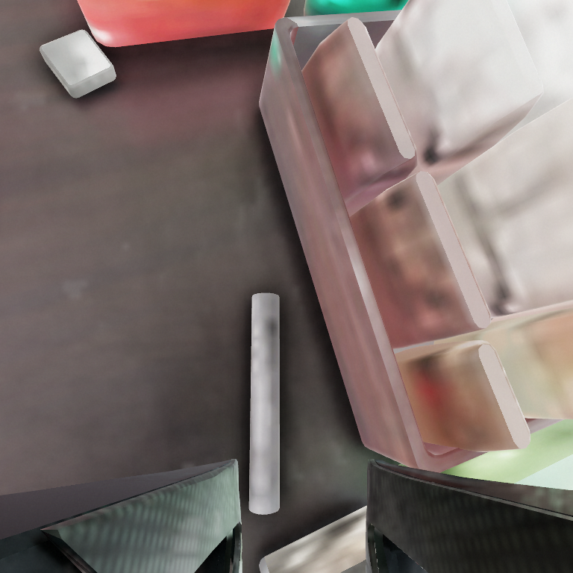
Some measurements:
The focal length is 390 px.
> camera to the point at (394, 85) distance pls
A rough figure will do.
0.13 m
> Depth to the thin grey rod @ (270, 461), please. A rough figure will do.
0.12 m
> I'd like the distance from the camera to the small grey block @ (77, 72). A rough figure will do.
0.14 m
> Which of the point at (488, 11) and the point at (366, 431) is at the front, depth-wise?
The point at (488, 11)
> Work out how far the reddish-brown tray @ (372, 400) is from the camera's viewpoint. A rough figure will do.
0.12 m
> What's the z-distance of the point at (489, 334) from the camera? A rough figure will do.
0.12 m
> Judge whether the point at (571, 189) lies more than 0.2 m away from the camera. True or false?
False
> What's the as-the-crow-flies distance from the thin grey rod @ (270, 461) to the reddish-brown tray @ (372, 400)? A rough figure will do.
0.04 m
